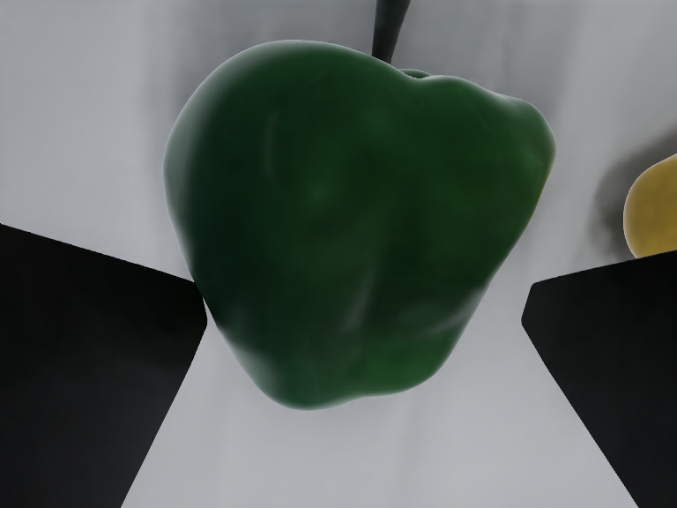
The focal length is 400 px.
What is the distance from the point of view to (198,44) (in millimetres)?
120

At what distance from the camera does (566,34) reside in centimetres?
13.6

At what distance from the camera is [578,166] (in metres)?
0.15

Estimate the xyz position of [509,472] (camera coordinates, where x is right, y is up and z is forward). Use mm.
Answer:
(78, -99, 182)

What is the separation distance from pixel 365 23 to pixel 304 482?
17.3 cm

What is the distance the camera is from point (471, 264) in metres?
0.07

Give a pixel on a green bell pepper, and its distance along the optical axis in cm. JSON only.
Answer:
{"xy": [345, 195], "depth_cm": 6.1}

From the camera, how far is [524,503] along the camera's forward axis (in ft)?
0.62

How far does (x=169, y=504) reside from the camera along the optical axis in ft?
0.52

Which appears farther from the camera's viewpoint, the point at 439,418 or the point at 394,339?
the point at 439,418

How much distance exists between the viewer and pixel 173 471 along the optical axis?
0.512ft

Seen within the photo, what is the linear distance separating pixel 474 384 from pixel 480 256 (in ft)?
0.36

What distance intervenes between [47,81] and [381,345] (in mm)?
120

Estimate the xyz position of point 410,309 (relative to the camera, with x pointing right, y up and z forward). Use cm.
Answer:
(1.4, -1.1, 8.1)

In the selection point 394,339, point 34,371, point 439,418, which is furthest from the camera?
point 439,418

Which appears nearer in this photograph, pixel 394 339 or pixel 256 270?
pixel 256 270

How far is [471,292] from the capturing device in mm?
80

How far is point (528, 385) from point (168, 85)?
6.97 inches
